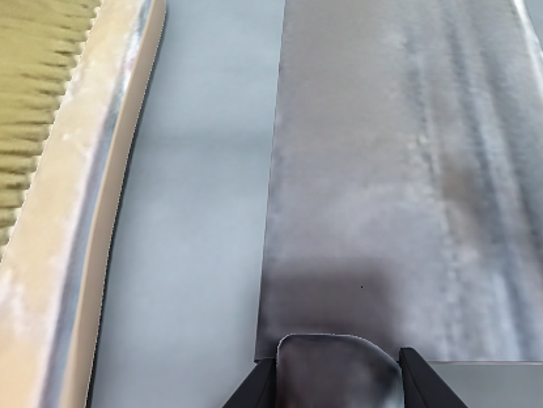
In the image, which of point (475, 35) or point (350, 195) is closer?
point (350, 195)

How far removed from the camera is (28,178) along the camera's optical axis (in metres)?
0.21

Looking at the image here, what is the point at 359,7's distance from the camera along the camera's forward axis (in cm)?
18.1

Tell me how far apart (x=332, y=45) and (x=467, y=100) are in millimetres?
53

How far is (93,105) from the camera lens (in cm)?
22.1

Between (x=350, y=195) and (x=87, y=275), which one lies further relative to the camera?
(x=87, y=275)

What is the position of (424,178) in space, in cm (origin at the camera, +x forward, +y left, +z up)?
(13.4, -4.5, 0.8)

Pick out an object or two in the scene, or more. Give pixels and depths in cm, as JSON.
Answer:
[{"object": "steel cleaver", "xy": [364, 258], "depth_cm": 12.2}]

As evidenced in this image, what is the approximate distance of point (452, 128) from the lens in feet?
0.47

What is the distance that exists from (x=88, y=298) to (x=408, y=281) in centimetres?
12.0

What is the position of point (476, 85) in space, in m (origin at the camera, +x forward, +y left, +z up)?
(0.152, -0.070, 0.040)

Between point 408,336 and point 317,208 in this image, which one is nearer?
point 408,336

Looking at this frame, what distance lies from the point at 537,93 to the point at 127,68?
17.7 cm

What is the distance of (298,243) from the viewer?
5.01 inches

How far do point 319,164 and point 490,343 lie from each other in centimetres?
6.8

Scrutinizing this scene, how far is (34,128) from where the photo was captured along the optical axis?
0.22m

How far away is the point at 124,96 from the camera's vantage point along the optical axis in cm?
22.4

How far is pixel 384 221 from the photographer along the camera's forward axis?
12.8 centimetres
